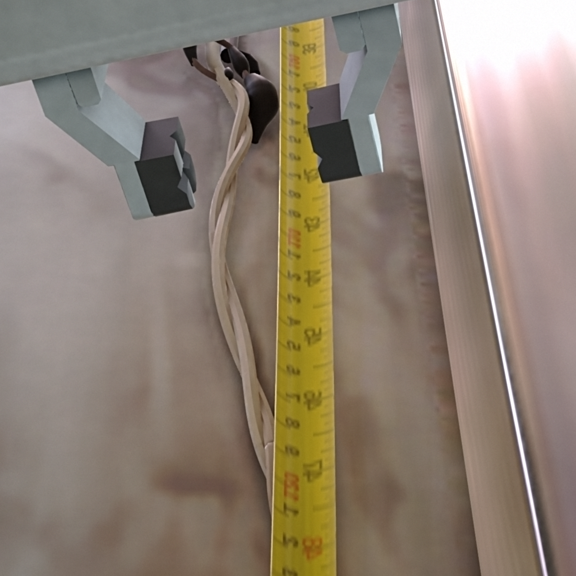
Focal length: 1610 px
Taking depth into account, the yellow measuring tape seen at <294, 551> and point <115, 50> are 12.1 cm apart.
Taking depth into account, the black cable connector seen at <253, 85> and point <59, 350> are 14.6 cm apart.
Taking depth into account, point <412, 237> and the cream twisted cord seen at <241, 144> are 6.5 cm apart.
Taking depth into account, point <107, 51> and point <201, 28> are 2.1 cm apart.
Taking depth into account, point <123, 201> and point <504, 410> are 20.5 cm apart.
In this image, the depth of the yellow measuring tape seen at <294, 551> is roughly 37.3 cm.
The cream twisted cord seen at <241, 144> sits 53.0 cm from the camera.
